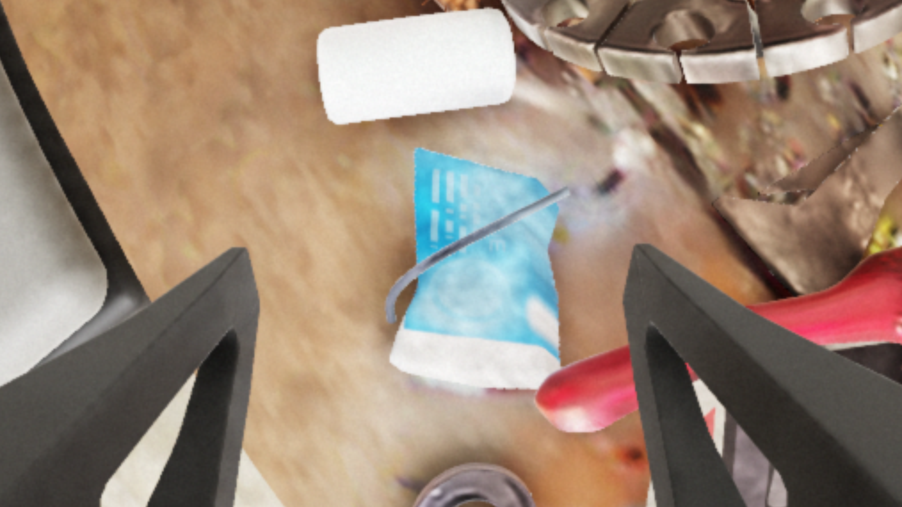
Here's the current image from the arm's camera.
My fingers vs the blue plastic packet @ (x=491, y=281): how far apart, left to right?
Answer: My estimate is 1.3 cm to the right.
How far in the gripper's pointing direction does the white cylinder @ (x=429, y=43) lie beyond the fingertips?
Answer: Around 7.6 cm to go.
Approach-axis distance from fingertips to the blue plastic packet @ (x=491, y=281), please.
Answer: Approximately 4.6 cm.
